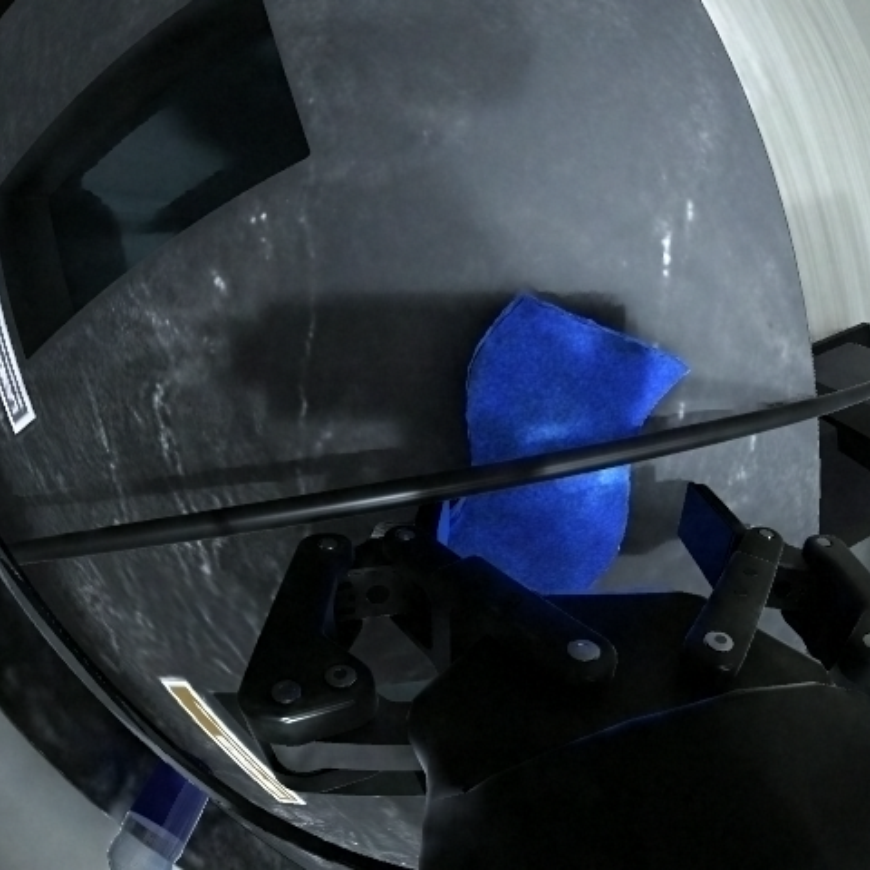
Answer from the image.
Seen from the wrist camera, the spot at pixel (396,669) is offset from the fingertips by 8.0 centimeters to the left.
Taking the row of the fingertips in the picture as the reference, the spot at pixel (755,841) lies below it.
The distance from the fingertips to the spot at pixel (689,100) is 16.7 centimeters.
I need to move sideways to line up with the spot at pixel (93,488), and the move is 27.1 centimeters to the left.
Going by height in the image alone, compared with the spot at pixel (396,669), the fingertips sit higher.
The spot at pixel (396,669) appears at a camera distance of 24.1 centimeters.
